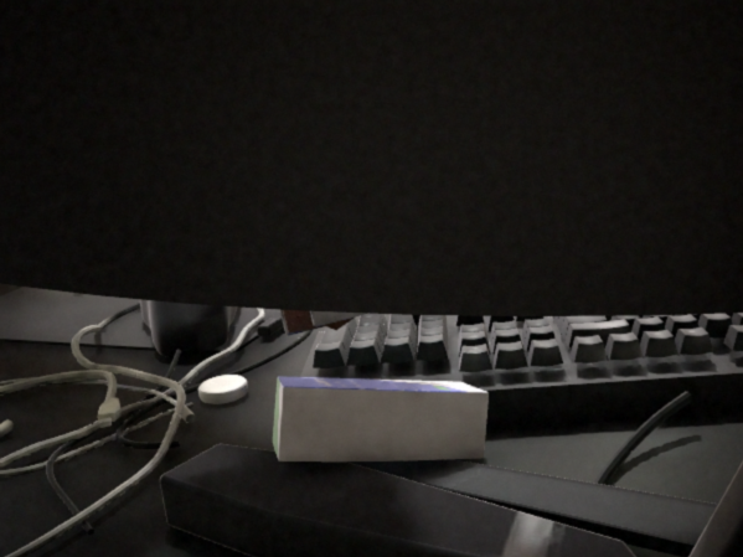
What length does the small box near [413, 418] have?
Answer: It's about 0.099 m long.
What's the range from the camera to the white round puck near [236, 386]?
Answer: Approximately 0.584 m.
